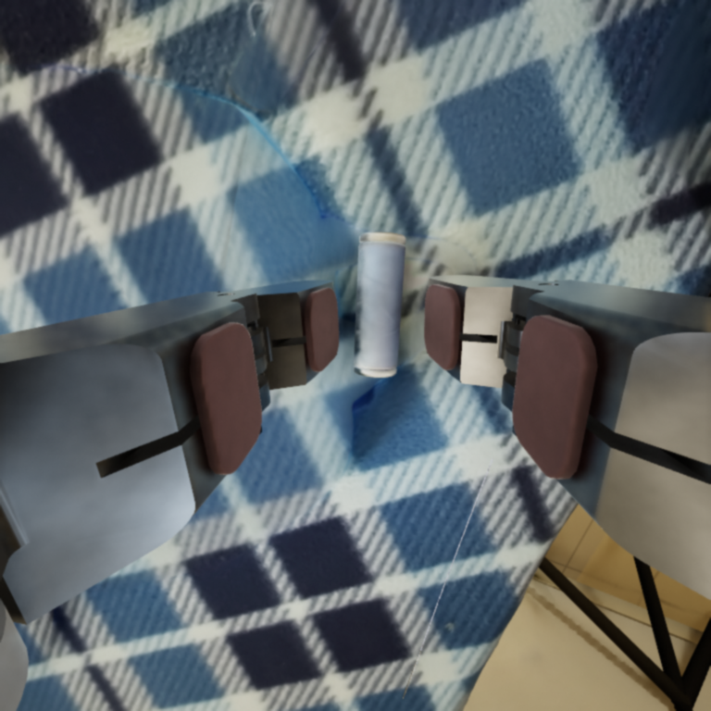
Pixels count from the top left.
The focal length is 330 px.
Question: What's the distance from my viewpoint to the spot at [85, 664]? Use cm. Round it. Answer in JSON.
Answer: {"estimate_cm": 22}

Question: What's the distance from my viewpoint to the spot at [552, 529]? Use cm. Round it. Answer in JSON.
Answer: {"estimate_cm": 18}

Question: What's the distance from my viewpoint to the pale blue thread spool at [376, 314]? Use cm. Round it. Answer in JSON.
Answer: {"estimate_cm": 14}

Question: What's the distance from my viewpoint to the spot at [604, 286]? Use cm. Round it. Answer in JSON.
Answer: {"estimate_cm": 8}

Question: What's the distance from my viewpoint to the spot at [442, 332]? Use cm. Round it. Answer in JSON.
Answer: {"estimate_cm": 12}

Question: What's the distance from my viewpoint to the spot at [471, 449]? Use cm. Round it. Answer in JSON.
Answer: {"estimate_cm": 17}

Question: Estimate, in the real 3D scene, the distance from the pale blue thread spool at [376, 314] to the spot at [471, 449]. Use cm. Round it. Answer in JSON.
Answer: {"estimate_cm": 9}

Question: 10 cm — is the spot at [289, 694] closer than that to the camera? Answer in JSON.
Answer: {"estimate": false}

